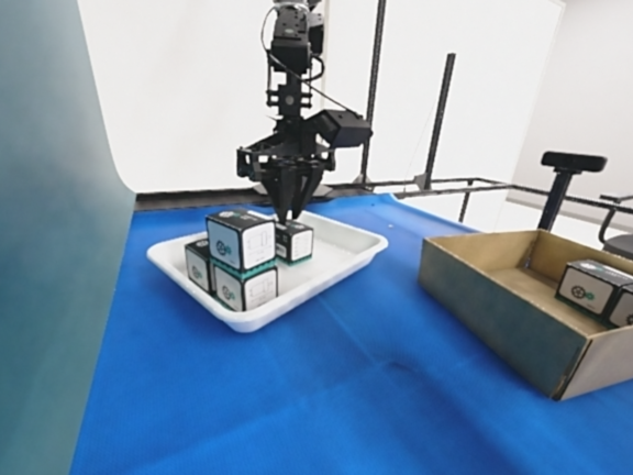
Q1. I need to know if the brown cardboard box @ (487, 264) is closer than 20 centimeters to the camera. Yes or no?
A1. No

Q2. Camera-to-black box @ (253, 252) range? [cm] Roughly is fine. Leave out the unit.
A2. 29

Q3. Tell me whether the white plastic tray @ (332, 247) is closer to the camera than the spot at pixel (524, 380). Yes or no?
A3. No

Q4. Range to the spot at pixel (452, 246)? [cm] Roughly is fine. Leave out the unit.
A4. 41

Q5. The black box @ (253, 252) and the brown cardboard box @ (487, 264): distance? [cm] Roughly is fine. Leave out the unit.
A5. 37

